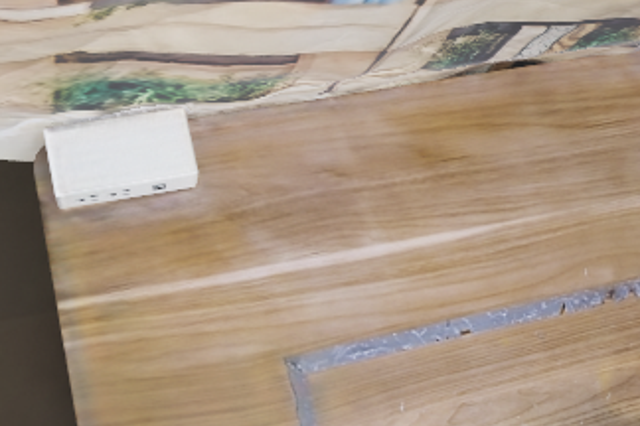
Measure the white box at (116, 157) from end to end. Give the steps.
Physical span: about 14.0 cm
Opposite edges: (49, 169), (193, 145)
Apparent span = sqrt((193 - 49)^2 + (169 - 145)^2) = 146 px
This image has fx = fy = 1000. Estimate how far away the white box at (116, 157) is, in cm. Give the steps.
Depth = focal length * physical span / apparent span = 1000 * 14.0 / 146 = 95.9 cm
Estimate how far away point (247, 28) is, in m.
0.819
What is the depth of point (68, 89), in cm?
88.8
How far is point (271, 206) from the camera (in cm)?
104.1
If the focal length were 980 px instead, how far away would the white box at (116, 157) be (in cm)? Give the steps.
Depth = focal length * physical span / apparent span = 980 * 14.0 / 146 = 94.0 cm
